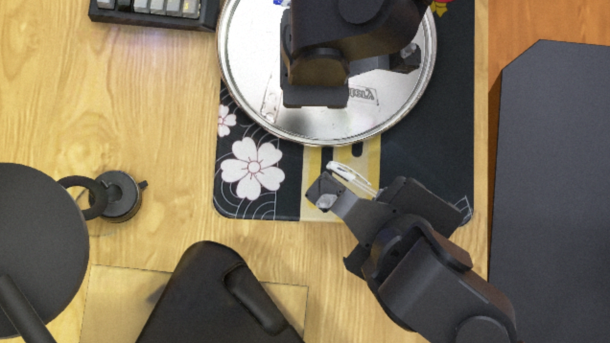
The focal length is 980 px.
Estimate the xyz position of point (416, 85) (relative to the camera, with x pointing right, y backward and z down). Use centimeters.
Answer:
(13.0, -113.5, -10.0)

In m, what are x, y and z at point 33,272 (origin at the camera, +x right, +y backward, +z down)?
(-0.155, -0.558, 0.058)

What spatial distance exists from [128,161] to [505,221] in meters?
0.723

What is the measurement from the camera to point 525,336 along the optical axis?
5.120ft

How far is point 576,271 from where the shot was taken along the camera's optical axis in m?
1.584

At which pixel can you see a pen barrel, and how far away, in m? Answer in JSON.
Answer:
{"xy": [370, 191], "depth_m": 0.964}

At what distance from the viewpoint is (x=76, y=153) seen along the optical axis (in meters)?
1.126

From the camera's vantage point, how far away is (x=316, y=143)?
1.118 m

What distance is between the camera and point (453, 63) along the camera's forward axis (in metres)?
1.144

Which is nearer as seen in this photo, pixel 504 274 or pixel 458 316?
pixel 458 316

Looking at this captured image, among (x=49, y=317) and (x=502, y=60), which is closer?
(x=49, y=317)

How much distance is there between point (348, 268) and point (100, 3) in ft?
1.519

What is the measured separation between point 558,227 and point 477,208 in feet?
1.780

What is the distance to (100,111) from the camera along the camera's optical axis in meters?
1.138

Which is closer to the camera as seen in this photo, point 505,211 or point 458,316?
point 458,316

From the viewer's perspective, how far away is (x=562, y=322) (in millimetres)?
1565

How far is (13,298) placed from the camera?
547 mm

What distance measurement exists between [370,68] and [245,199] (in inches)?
9.07

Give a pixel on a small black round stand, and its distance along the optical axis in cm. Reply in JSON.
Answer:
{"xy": [107, 192], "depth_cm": 109.1}
